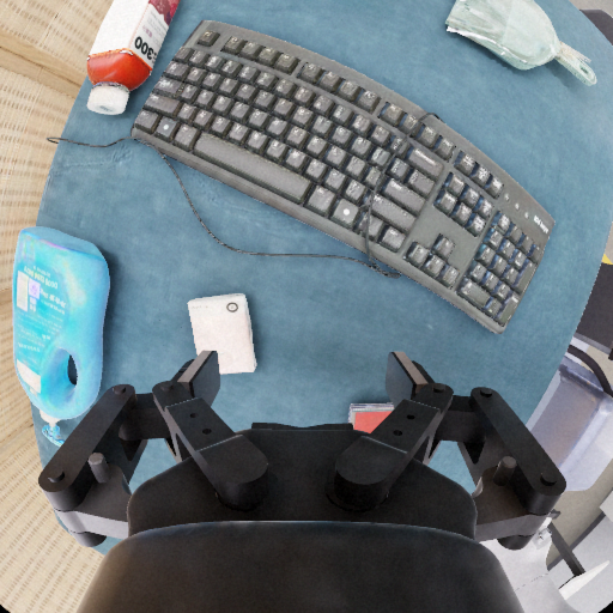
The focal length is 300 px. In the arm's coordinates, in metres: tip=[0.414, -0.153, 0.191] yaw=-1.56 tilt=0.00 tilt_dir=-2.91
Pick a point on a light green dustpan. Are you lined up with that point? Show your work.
Light green dustpan: at (507, 35)
Where the gripper would land: (303, 303)
Error right in the image ≈ 0.221 m
Error up in the image ≈ 0.315 m
Image right, in the arm's axes = (cos(yaw), sin(yaw)) = (cos(-1.56), sin(-1.56)) = (0.011, -1.000)
Image up, in the arm's axes = (-sin(yaw), cos(yaw)) = (1.000, 0.011)
Move = error right × image right + error up × image up = 0.221 × (0.011, -1.000) + 0.315 × (1.000, 0.011) = (0.317, -0.218) m
Target = tip + move = (0.414, -0.153) + (0.317, -0.218) = (0.731, -0.371) m
Length of the move = √(0.317² + (-0.218)²) = 0.385 m
Lined up (within 0.02 m)? 0.385 ≥ 0.02, so no
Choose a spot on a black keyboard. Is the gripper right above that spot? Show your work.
Black keyboard: at (325, 178)
Where the gripper would land: (303, 303)
Error right in the image ≈ 0.017 m
Error up in the image ≈ 0.113 m
Image right, in the arm's axes = (cos(yaw), sin(yaw)) = (cos(-1.56), sin(-1.56)) = (0.011, -1.000)
Image up, in the arm's axes = (-sin(yaw), cos(yaw)) = (1.000, 0.011)
Move = error right × image right + error up × image up = 0.017 × (0.011, -1.000) + 0.113 × (1.000, 0.011) = (0.113, -0.016) m
Target = tip + move = (0.414, -0.153) + (0.113, -0.016) = (0.527, -0.169) m
Length of the move = √(0.113² + (-0.016)²) = 0.114 m
Lined up (within 0.02 m)? 0.114 ≥ 0.02, so no
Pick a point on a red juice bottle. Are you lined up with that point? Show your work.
Red juice bottle: at (117, 55)
Where the gripper would land: (303, 303)
Error right in the image ≈ -0.171 m
Error up in the image ≈ 0.245 m
Image right, in the arm's axes = (cos(yaw), sin(yaw)) = (cos(-1.56), sin(-1.56)) = (0.011, -1.000)
Image up, in the arm's axes = (-sin(yaw), cos(yaw)) = (1.000, 0.011)
Move = error right × image right + error up × image up = -0.171 × (0.011, -1.000) + 0.245 × (1.000, 0.011) = (0.243, 0.174) m
Target = tip + move = (0.414, -0.153) + (0.243, 0.174) = (0.657, 0.021) m
Length of the move = √(0.243² + 0.174²) = 0.299 m
Lined up (within 0.02 m)? 0.299 ≥ 0.02, so no
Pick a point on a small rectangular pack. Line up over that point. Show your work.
Small rectangular pack: at (230, 320)
Where the gripper would land: (303, 303)
Error right in the image ≈ -0.065 m
Error up in the image ≈ -0.010 m
Image right, in the arm's axes = (cos(yaw), sin(yaw)) = (cos(-1.56), sin(-1.56)) = (0.011, -1.000)
Image up, in the arm's axes = (-sin(yaw), cos(yaw)) = (1.000, 0.011)
Move = error right × image right + error up × image up = -0.065 × (0.011, -1.000) + (-0.010) × (1.000, 0.011) = (-0.011, 0.065) m
Target = tip + move = (0.414, -0.153) + (-0.011, 0.065) = (0.403, -0.088) m
Length of the move = √((-0.011)² + 0.065²) = 0.066 m
Lined up before the move (within 0.02 m)? 0.066 ≥ 0.02, so no
